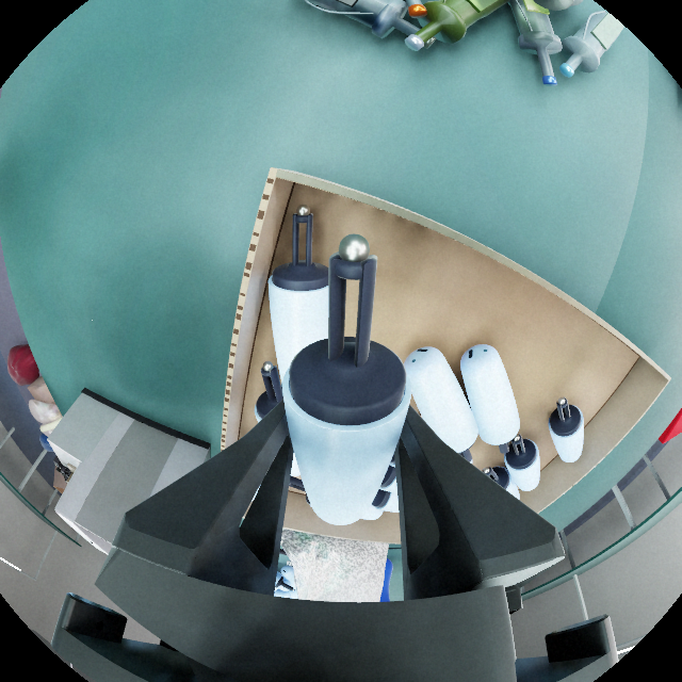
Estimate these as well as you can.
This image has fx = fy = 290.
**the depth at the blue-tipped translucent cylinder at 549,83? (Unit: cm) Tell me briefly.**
The blue-tipped translucent cylinder at 549,83 appears at a camera distance of 9.7cm.

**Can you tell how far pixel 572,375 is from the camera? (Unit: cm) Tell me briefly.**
Pixel 572,375 is at a depth of 22.6cm.

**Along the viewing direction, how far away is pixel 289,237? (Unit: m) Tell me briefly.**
Pixel 289,237 lies at roughly 0.176m from the camera.

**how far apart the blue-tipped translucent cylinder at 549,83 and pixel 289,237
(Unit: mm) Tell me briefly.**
The blue-tipped translucent cylinder at 549,83 and pixel 289,237 sit about 205mm from each other.

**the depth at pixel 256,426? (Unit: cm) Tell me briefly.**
Pixel 256,426 lies at roughly 8.1cm from the camera.

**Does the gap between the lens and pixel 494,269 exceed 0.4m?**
no

